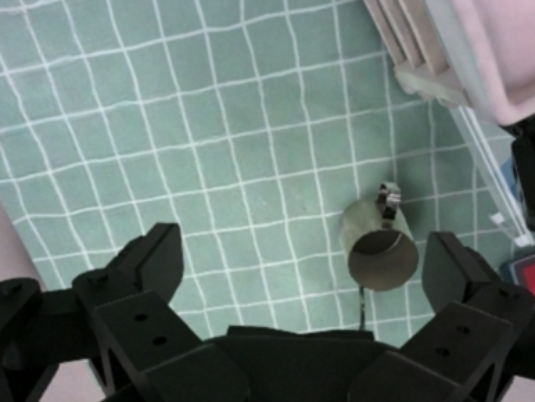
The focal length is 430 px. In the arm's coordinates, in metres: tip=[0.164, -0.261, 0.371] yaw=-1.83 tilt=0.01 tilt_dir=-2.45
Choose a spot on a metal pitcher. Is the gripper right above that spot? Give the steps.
Metal pitcher: pixel (381, 223)
Going straight down, the gripper lands at: (304, 122)
Error right in the picture ≈ 0.070 m
Error up in the picture ≈ -0.074 m
Picture right, in the arm's axes = (cos(yaw), sin(yaw)) = (cos(-1.83), sin(-1.83)) = (-0.256, -0.967)
Picture up, in the arm's axes = (-sin(yaw), cos(yaw)) = (0.967, -0.256)
Move = error right × picture right + error up × picture up = 0.070 × (-0.256, -0.967) + (-0.074) × (0.967, -0.256) = (-0.089, -0.049) m
New position = tip + move = (0.164, -0.261) + (-0.089, -0.049) = (0.075, -0.310) m
Distance to move = √((-0.089)² + (-0.049)²) = 0.102 m
Lined up (within 0.02 m)? 0.102 ≥ 0.02, so no
